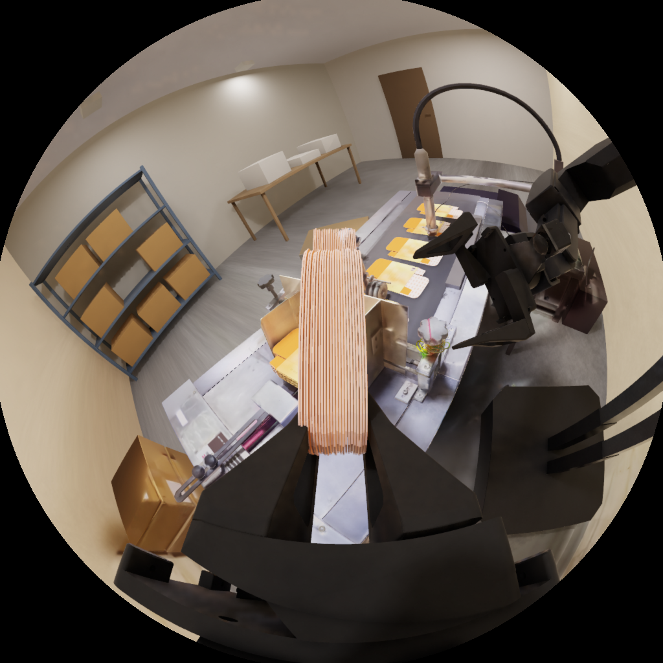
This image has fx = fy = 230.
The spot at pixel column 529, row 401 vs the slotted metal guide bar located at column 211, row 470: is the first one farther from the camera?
yes
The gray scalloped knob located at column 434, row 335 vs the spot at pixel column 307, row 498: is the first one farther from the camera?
yes
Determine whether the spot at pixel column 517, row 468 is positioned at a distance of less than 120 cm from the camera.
yes
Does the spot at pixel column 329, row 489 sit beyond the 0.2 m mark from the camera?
yes
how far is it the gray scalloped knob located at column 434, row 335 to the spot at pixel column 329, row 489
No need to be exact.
That's roughly 0.29 m.
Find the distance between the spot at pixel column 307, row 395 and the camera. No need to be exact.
It's about 0.08 m away.
